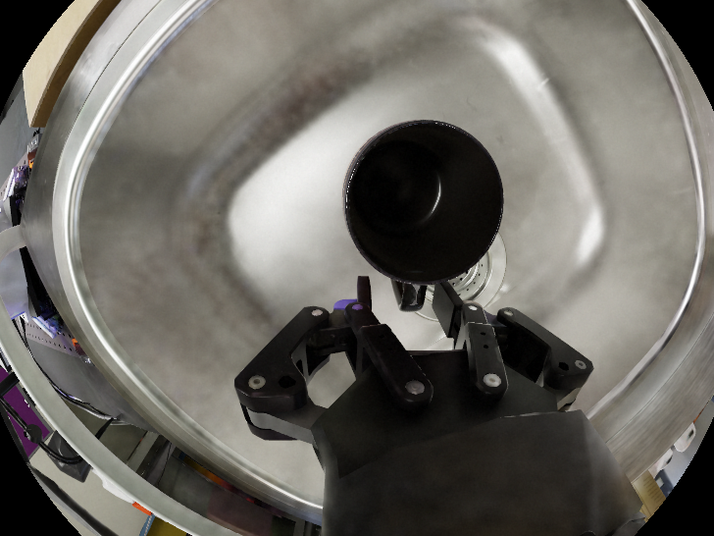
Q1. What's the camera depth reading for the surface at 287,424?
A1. Approximately 71 mm.

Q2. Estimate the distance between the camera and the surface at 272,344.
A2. Approximately 94 mm.

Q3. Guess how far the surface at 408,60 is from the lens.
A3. Approximately 183 mm.

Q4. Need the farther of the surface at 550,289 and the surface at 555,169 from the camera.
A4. The surface at 550,289.

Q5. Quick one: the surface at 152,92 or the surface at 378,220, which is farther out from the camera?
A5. The surface at 378,220.

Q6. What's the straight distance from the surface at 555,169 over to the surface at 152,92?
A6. Approximately 331 mm.

